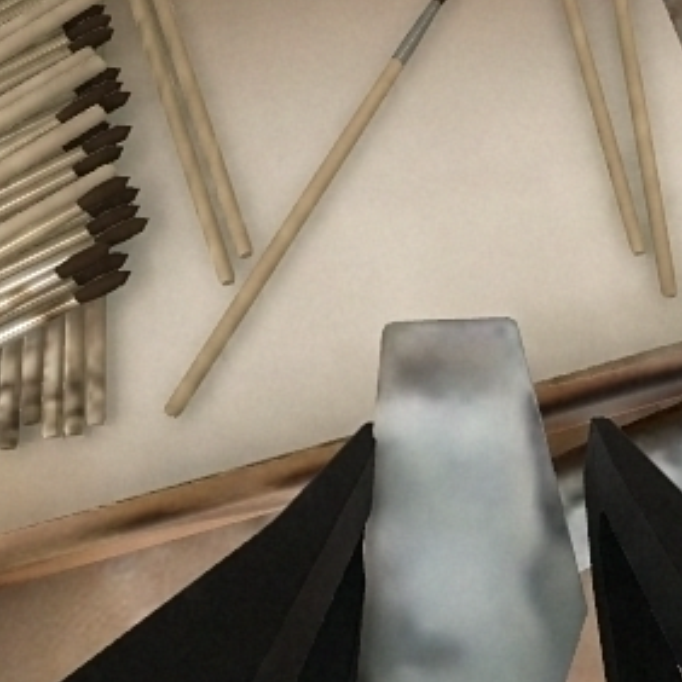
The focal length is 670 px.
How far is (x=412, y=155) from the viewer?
24.4cm

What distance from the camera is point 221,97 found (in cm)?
26.7

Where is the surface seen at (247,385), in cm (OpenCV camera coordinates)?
(-2.6, 1.3, 23.1)

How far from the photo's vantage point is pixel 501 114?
0.242 meters

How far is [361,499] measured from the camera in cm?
9.6

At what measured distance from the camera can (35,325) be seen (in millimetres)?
239

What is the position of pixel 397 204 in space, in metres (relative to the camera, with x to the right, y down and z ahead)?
(0.023, -0.050, 0.240)

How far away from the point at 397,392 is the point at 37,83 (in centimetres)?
21.8

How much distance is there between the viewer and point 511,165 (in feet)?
0.773

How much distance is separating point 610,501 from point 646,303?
144mm

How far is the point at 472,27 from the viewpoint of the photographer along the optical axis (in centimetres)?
25.6

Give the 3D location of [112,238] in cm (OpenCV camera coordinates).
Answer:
(-7.1, -3.6, 24.0)

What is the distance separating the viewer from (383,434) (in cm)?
10.6

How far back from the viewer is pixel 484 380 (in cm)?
10.4
